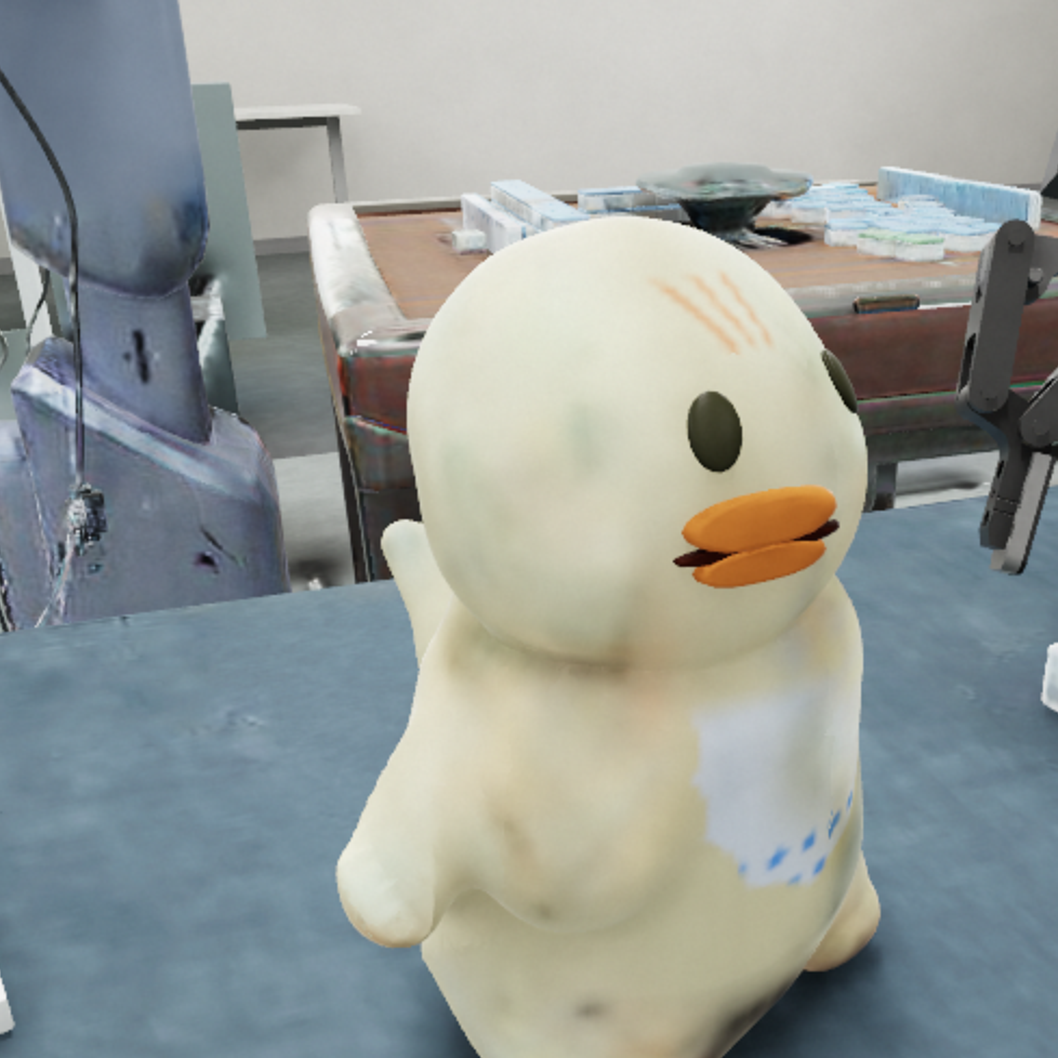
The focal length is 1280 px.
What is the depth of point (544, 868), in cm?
24.9
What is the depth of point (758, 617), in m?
0.246
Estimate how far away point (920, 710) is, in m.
0.475
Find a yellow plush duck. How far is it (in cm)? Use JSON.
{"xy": [641, 554], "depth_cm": 22.9}
